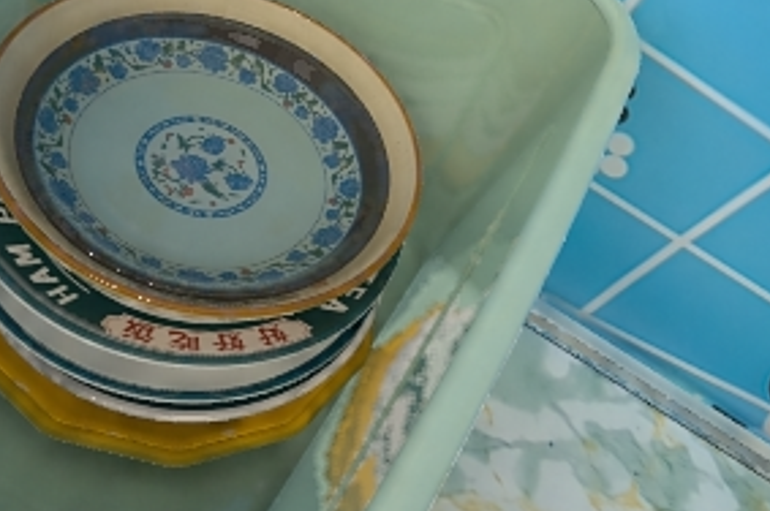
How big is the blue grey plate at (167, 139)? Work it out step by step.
True size ≈ 15.0 cm
Edge pixels: (19, 96), (383, 217)
Apparent size = sqrt((383 - 19)^2 + (217 - 96)^2) = 384 px
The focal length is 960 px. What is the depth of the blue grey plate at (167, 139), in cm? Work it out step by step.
Distance = focal length * true size / apparent size = 960 * 15.0 / 384 = 37.5 cm
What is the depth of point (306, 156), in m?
0.426
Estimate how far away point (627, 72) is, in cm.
37.5
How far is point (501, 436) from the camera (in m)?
0.479
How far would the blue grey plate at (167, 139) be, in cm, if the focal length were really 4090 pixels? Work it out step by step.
Distance = focal length * true size / apparent size = 4090 * 15.0 / 384 = 159.8 cm
